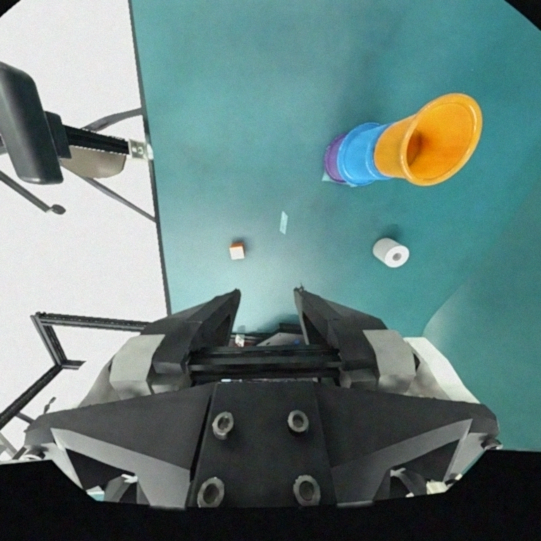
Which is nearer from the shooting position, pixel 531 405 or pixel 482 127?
pixel 482 127

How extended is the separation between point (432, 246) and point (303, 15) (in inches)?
17.52

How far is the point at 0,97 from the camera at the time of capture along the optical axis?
0.160m

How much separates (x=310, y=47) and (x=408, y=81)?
0.157 meters

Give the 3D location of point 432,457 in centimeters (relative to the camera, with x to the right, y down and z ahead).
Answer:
(5.1, 5.8, 6.0)

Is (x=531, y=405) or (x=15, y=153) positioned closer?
(x=15, y=153)

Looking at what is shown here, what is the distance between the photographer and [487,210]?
1.249 ft

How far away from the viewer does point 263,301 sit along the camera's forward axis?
18.42 inches

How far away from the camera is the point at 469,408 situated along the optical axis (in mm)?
62

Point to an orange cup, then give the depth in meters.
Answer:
[404,151], 0.153 meters

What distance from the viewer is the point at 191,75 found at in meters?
0.283

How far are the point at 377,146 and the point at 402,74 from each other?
210 millimetres

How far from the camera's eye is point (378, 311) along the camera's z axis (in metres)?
0.488

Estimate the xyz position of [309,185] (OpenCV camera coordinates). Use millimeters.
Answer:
(72, -155, 353)

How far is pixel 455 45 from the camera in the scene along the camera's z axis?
27.4 cm

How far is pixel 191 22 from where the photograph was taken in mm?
259

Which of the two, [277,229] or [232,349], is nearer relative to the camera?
[232,349]

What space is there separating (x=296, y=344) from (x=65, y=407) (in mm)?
449
